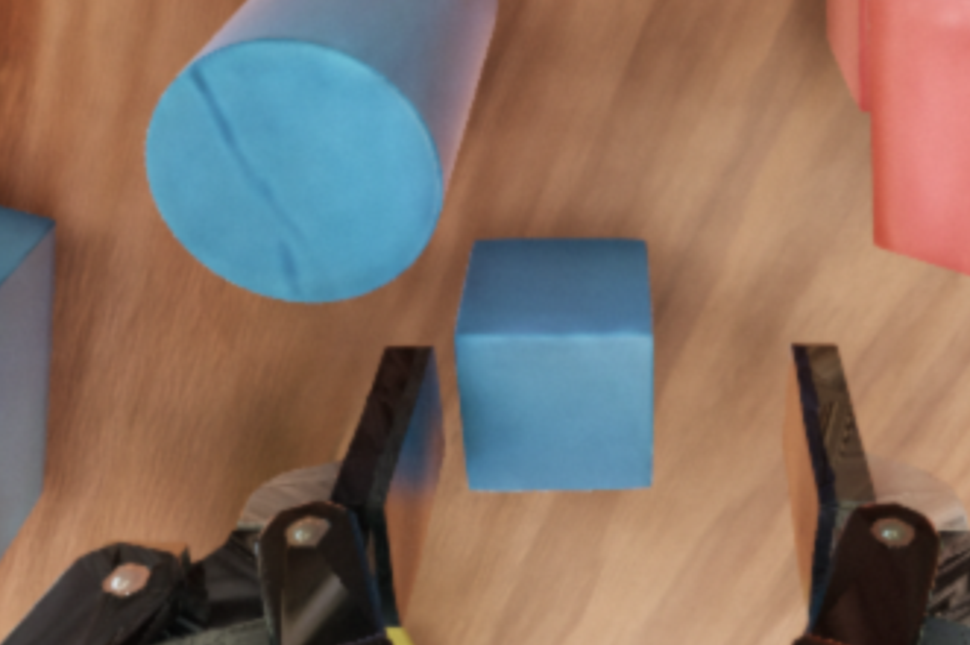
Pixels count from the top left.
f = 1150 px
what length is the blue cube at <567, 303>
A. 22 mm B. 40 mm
B.
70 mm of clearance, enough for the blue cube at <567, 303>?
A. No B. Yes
B.
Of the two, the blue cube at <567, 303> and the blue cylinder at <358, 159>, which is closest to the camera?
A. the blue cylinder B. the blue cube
A.
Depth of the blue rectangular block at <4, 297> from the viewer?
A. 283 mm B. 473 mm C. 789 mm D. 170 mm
D.
